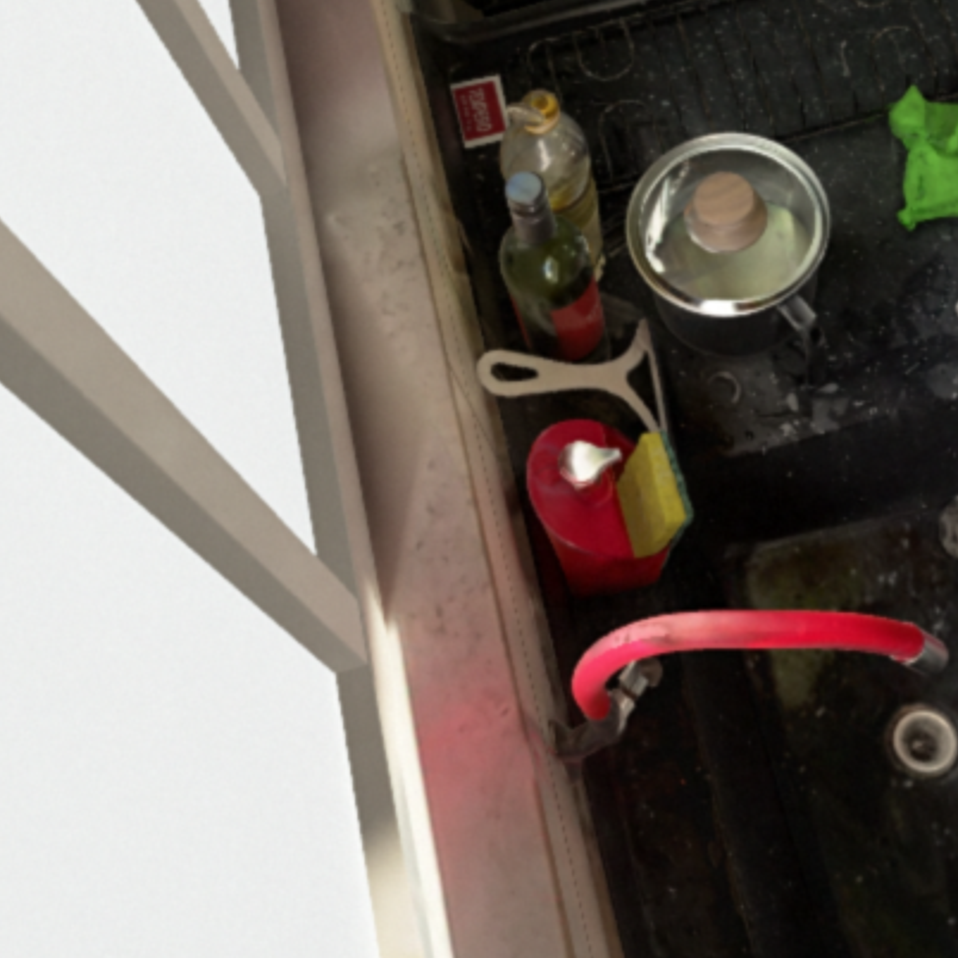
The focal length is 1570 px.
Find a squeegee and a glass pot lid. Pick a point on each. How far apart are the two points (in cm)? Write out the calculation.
Squeegee: pixel (554, 372), depth ≈ 132.7 cm
Glass pot lid: pixel (770, 225), depth ≈ 132.7 cm
Gap across the image ≈ 22.2 cm
Depth gap = 132.7 − 132.7 = 0.0 cm
Distance = √(gap across the image² + depth gap²) = √(22.2² + 0.0²) = 22.2 cm
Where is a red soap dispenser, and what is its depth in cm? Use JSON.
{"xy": [592, 506], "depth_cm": 121.7}
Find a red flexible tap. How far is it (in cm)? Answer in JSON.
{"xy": [789, 625], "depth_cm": 91.3}
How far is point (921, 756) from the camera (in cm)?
136.5
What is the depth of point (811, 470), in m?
1.405
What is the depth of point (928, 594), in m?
1.414
